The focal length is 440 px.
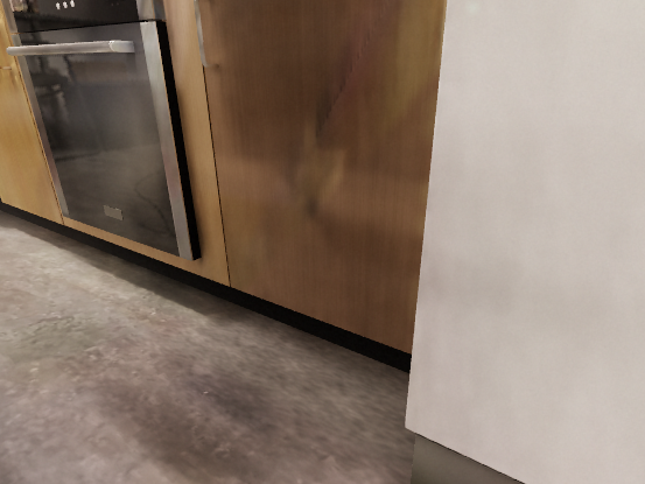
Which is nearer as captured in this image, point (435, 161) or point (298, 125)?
point (435, 161)

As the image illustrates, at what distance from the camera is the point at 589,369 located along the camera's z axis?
1.268ft

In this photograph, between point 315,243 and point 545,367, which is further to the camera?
point 315,243

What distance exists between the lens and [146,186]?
1029mm

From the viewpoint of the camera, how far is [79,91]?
1077 mm

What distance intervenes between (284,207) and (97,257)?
0.934m

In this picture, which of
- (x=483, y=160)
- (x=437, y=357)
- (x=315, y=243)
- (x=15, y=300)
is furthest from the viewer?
(x=15, y=300)

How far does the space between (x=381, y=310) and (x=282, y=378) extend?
256 mm

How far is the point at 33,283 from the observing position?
128.9 cm

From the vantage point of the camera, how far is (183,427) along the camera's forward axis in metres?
0.733

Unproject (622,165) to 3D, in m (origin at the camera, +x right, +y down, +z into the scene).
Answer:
(0.227, -0.055, 0.339)

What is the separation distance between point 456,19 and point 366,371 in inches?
25.82

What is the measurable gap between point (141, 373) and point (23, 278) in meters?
0.700

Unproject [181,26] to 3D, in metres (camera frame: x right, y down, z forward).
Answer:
(-0.250, -0.374, 0.856)

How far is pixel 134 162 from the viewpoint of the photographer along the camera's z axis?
40.52 inches

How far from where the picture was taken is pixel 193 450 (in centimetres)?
68.3

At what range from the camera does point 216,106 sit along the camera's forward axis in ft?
2.825
